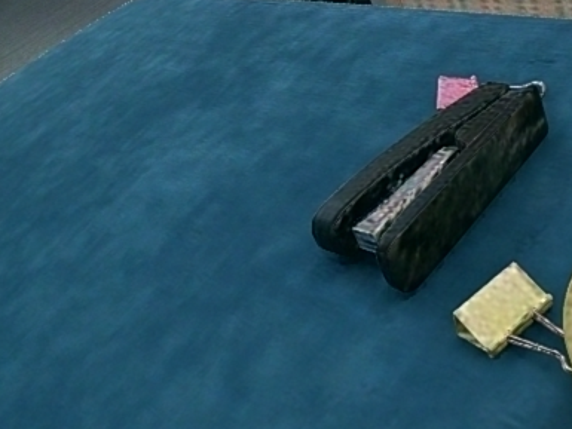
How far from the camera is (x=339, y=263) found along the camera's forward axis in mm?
356

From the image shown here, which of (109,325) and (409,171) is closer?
(409,171)

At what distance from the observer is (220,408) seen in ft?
1.038

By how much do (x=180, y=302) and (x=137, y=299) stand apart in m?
0.028

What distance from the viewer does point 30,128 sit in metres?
0.635

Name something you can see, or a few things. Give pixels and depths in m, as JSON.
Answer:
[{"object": "yellow binder clip", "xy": [486, 330], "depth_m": 0.282}, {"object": "black stapler", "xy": [407, 195], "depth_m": 0.341}]

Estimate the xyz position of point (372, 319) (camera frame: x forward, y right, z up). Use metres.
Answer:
(0.320, 0.036, -0.043)

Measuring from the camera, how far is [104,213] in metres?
0.479

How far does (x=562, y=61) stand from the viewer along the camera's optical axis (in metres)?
0.412

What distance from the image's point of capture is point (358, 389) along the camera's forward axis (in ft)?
0.968

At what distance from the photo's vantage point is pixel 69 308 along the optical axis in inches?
16.34

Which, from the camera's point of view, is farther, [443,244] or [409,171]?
[409,171]

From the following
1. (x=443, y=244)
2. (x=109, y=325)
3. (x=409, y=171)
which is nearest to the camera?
(x=443, y=244)

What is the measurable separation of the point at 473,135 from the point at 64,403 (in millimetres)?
216

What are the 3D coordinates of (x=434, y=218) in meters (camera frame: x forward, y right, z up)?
(0.318, 0.061, -0.002)

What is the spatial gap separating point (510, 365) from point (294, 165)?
0.195 m

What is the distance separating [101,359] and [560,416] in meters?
0.210

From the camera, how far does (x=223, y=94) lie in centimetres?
54.6
